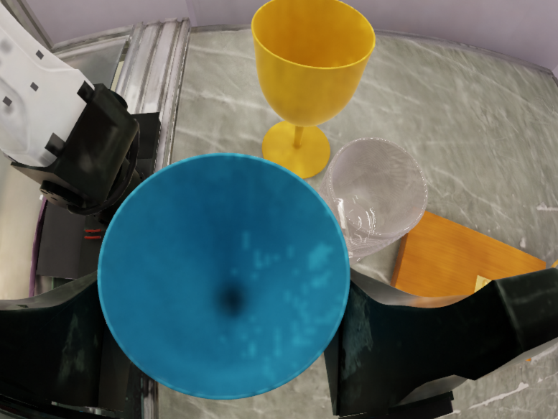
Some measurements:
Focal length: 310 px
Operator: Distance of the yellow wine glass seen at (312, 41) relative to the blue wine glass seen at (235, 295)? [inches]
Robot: 8.1 inches or so.
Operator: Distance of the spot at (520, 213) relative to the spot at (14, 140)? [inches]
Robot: 19.9 inches or so.
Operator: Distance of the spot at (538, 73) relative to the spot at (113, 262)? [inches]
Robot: 28.0 inches or so.
